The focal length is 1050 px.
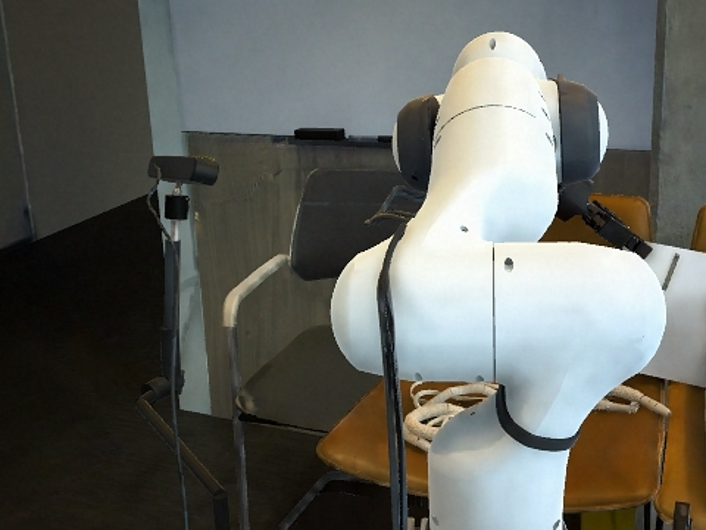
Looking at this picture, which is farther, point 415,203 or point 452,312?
point 415,203

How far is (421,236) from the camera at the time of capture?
0.83 m

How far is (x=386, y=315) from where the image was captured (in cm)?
74.4

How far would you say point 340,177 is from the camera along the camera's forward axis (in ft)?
8.50

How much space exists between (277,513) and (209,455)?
15.29 inches

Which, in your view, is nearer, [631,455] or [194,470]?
[194,470]

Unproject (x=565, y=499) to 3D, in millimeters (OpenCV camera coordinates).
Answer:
(272, 301, 1365)

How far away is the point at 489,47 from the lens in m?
1.14

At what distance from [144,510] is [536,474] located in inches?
82.66

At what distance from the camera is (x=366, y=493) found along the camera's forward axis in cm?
278.3

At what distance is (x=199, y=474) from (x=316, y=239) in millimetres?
1442

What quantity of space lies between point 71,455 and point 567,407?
2.50 metres

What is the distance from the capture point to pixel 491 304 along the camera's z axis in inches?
30.76

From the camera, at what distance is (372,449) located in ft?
4.84

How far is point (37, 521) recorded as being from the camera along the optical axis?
8.894ft

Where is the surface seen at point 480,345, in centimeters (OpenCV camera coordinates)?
(9.4, 5.9, 78.7)

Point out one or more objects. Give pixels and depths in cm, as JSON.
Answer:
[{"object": "white rope", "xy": [446, 392], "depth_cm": 161.0}]

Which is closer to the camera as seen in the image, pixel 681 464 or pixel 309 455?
pixel 681 464
